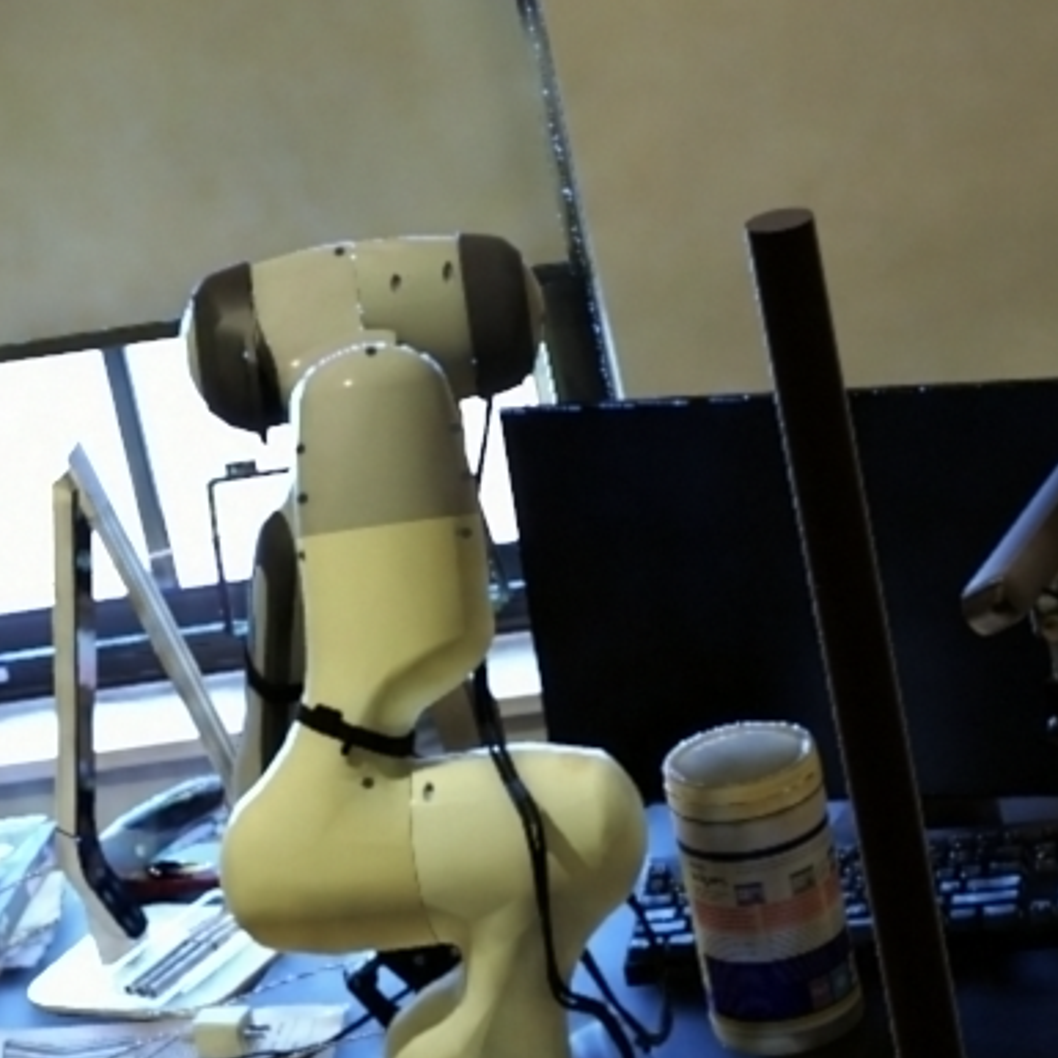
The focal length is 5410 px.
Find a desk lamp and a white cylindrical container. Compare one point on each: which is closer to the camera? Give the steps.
Desk lamp: at (100, 886), depth ≈ 410.6 cm
White cylindrical container: at (729, 828), depth ≈ 370.4 cm
Comparison: 370.4 < 410.6
Answer: white cylindrical container
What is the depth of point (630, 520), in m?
3.909
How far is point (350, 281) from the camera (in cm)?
324.7
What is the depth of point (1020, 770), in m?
3.863
